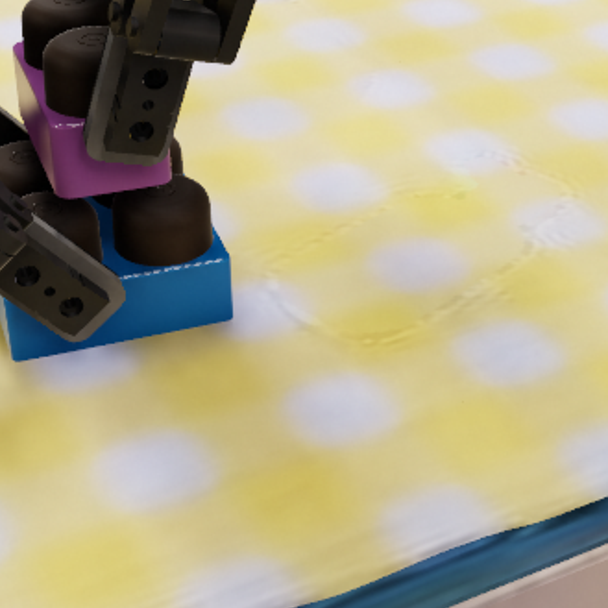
In camera coordinates, the spot at pixel 268,315 has a depth of 46.8 centimetres.
The spot at pixel 213,187 sits 53.2 centimetres from the camera.
The actual distance between the spot at pixel 268,315 and the spot at pixel 337,353 is close to 2.8 centimetres.
The spot at pixel 215,278 lies at roughly 45.7 centimetres from the camera.
Straight-line distance, the spot at pixel 213,187 to the spot at pixel 422,603: 20.3 centimetres.
Looking through the camera, the spot at pixel 313,440 is about 41.9 centimetres away.
